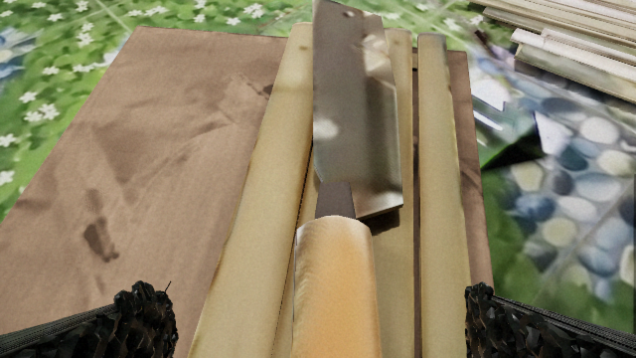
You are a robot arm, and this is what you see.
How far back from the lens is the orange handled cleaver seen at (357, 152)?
209 mm.
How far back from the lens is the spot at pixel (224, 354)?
161 mm.
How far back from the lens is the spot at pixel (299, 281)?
154 mm.
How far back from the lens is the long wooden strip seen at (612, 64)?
663 mm.
